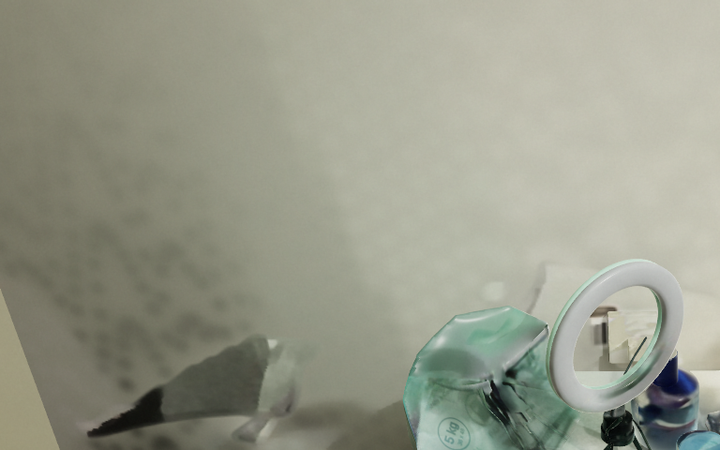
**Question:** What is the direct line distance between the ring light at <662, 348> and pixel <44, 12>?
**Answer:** ~0.87 m.

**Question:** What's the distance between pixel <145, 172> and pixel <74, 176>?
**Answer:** ~0.11 m.

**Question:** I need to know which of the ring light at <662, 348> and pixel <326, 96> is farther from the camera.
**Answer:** Pixel <326, 96>.

